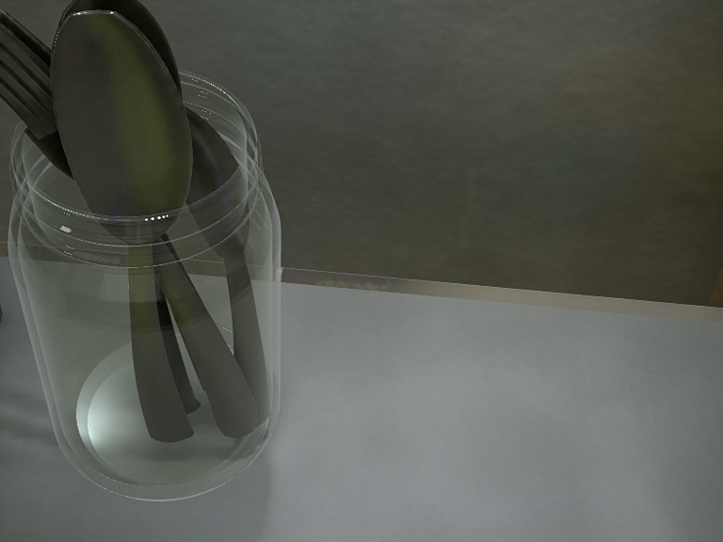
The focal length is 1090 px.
What is the distance between the camera and point (182, 157)? In centimetres, please. Number only.
31.3

What's the distance to the spoon @ (143, 151) from the camera position? In centimetres, please. Number only.
31.7

Which is farther from the spot the photo was taken from, point (648, 306) or the clear glass jar @ (116, 297)?
point (648, 306)

Which one's further back, point (236, 484) or point (544, 319)?
point (544, 319)

Give an estimate of the distance between point (648, 306) and the clear glass jar @ (116, 297). In centimetres, please. Number only.
24.7

